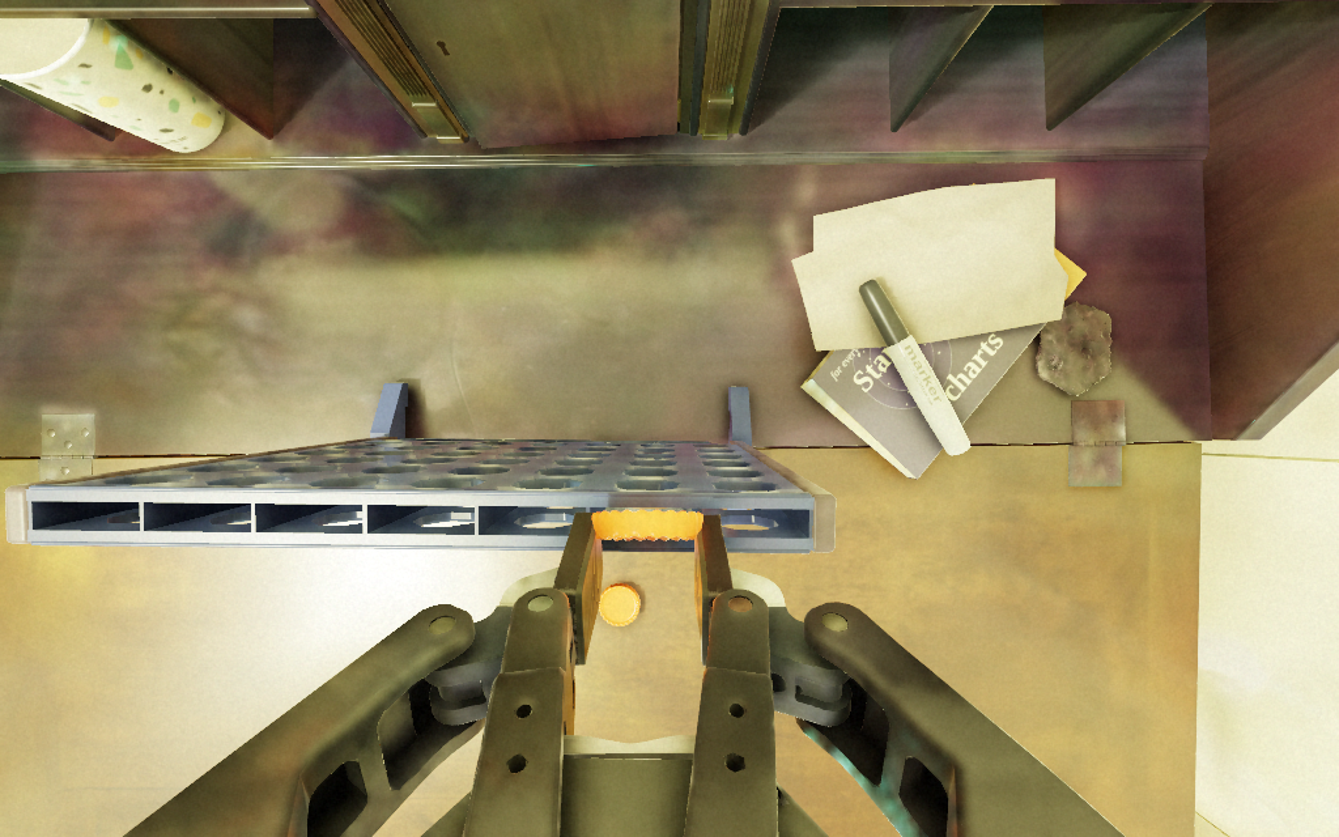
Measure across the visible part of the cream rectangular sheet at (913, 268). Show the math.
Actual size ~ 18.1 cm
Edge pixels: (800, 287), (1053, 245)
Size in pixels = sqrt((1053 - 800)**2 + (287 - 245)**2) = 256 px
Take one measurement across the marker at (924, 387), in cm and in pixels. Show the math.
Actual size ~ 8.8 cm
Edge pixels: (899, 342), (961, 453)
Size in pixels = sqrt((961 - 899)**2 + (453 - 342)**2) = 127 px
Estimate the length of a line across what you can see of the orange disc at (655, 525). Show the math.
Actual size ~ 3.0 cm
Edge pixels: (593, 525), (702, 525)
Size in pixels = 702 - 593 = 109 px
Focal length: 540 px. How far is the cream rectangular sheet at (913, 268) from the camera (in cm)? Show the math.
Depth = focal length * actual size / size in pixels = 540 * 18.1 / 256 = 38.2 cm
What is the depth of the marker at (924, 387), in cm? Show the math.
Depth = focal length * actual size / size in pixels = 540 * 8.8 / 127 = 37.4 cm
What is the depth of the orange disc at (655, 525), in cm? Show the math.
Depth = focal length * actual size / size in pixels = 540 * 3.0 / 109 = 14.9 cm
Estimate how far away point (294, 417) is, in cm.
41.5
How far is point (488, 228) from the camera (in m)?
0.419
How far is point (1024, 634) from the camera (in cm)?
42.1
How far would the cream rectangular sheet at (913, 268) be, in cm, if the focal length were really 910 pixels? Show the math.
Depth = focal length * actual size / size in pixels = 910 * 18.1 / 256 = 64.3 cm
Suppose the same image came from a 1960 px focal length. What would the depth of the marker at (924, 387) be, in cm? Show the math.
Depth = focal length * actual size / size in pixels = 1960 * 8.8 / 127 = 135.8 cm
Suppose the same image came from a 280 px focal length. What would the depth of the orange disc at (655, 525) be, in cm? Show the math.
Depth = focal length * actual size / size in pixels = 280 * 3.0 / 109 = 7.7 cm
